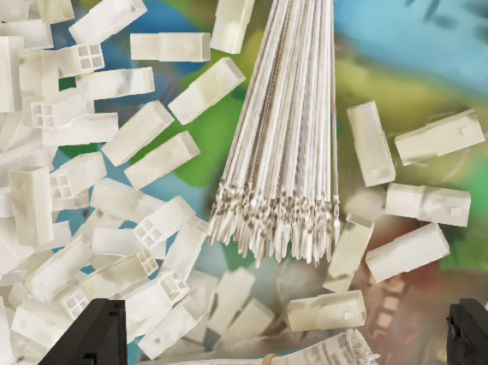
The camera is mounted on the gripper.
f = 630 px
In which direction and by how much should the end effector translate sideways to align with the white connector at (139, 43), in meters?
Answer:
Left by 0.047 meters
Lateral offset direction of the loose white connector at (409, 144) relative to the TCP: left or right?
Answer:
Right
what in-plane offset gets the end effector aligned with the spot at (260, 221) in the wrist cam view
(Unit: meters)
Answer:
Left by 0.005 meters, then up by 0.004 meters
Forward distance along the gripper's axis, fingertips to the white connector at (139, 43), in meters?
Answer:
0.092 meters
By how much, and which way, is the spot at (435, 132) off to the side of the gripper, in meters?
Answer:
Right by 0.050 meters
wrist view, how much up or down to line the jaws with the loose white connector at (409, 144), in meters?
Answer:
Up by 0.031 meters
